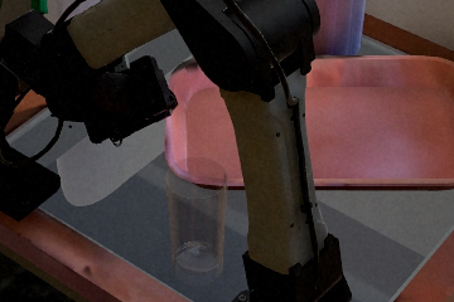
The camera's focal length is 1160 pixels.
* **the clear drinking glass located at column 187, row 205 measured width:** 5.7 centimeters
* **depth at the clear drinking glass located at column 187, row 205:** 115.8 centimeters
